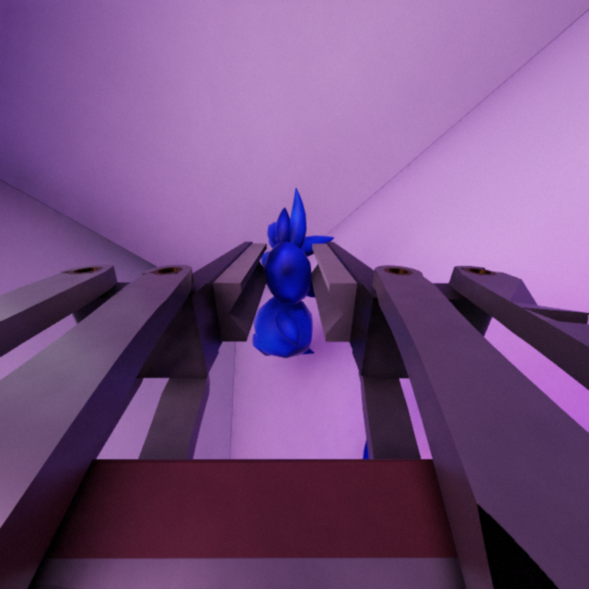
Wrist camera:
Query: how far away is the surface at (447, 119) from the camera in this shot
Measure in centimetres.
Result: Approximately 20.7 centimetres
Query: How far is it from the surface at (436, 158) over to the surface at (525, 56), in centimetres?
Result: Approximately 10.0 centimetres
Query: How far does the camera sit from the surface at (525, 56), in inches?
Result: Approximately 7.3 inches
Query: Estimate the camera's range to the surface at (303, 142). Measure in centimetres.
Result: Approximately 20.3 centimetres
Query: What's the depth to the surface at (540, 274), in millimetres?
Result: Approximately 111 millimetres
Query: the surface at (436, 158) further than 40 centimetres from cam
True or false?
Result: False
